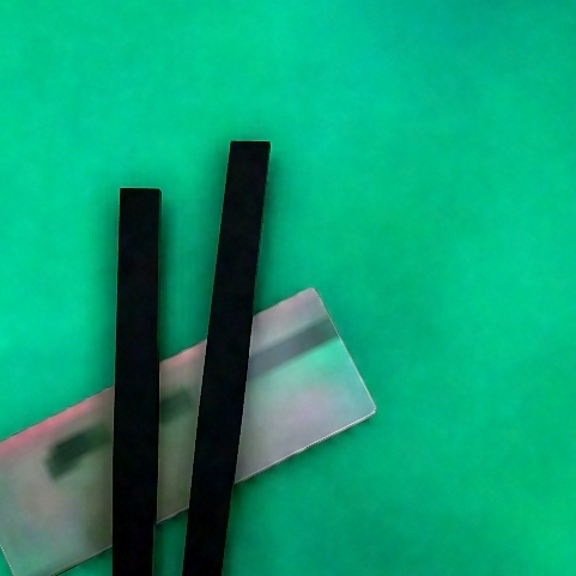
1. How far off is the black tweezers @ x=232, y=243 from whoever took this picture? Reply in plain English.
4.9 in, roughly.
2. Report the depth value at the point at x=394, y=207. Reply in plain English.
The depth is 5.1 in.
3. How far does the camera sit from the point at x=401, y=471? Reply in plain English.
It's about 4.8 in away.
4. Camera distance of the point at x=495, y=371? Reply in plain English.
4.9 in from the camera.
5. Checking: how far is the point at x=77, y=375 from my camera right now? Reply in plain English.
Roughly 5.0 in.
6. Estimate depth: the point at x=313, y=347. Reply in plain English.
That's 4.9 in.
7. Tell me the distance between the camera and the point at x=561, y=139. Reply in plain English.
It's roughly 5.1 in from the lens.
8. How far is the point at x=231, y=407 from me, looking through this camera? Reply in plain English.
It's 4.8 in away.
